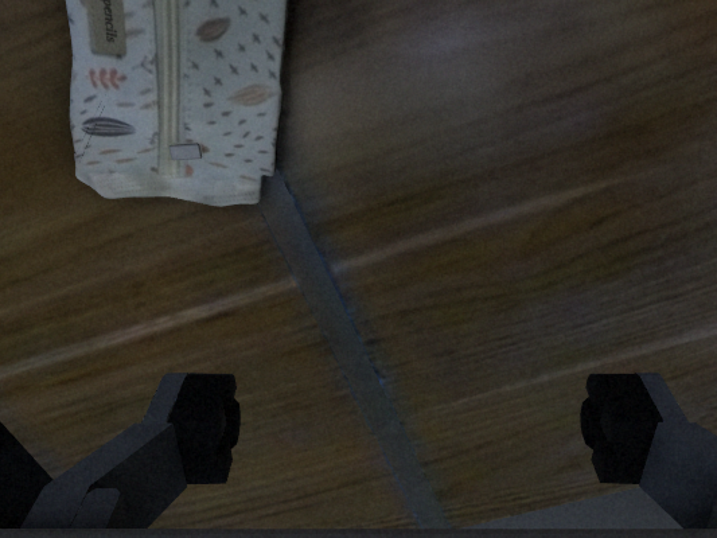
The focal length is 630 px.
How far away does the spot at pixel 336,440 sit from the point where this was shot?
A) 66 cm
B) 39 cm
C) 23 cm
B
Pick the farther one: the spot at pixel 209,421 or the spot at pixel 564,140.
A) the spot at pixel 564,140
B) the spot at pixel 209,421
A
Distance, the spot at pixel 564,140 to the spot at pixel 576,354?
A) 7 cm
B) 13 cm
B
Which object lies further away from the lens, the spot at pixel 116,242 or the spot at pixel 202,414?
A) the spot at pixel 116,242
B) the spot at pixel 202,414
A
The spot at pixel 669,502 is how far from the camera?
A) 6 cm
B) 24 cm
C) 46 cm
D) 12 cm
D
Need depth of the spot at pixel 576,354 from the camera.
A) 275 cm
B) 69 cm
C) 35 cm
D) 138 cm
C
